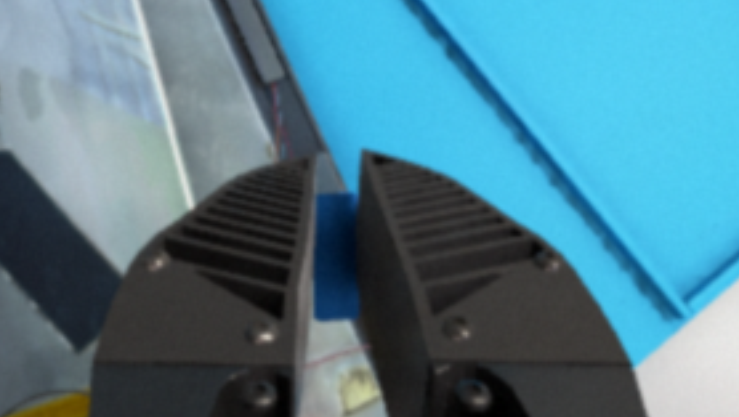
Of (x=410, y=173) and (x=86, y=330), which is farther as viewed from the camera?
(x=86, y=330)

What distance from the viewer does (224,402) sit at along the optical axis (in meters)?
0.07

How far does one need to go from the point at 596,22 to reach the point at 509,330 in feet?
0.50

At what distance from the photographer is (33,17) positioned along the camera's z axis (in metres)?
0.18

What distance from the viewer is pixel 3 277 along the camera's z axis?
0.17 metres

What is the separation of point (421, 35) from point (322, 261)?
0.09m

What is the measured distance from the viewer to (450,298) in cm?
9.1

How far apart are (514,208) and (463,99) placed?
35mm

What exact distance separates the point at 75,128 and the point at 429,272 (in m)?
0.12

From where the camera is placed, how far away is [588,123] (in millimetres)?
202

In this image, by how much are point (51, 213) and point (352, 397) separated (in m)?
0.09

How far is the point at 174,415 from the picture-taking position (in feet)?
0.22

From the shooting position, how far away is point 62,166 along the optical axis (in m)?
0.17

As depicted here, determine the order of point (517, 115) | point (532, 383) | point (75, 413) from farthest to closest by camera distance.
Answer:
point (517, 115) → point (75, 413) → point (532, 383)

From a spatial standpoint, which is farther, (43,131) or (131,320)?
(43,131)

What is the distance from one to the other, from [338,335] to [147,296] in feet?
0.33

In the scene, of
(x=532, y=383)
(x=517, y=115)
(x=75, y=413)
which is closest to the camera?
(x=532, y=383)

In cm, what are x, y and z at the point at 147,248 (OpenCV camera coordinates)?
(-3.1, 0.6, 9.3)

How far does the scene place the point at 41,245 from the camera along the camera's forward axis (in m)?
0.17

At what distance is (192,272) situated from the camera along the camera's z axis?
3.50 inches

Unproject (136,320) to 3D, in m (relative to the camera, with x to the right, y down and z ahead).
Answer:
(-0.028, 0.013, 0.079)

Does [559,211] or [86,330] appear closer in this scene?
[86,330]

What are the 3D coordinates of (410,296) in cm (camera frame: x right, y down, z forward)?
(0.5, 1.1, 8.7)
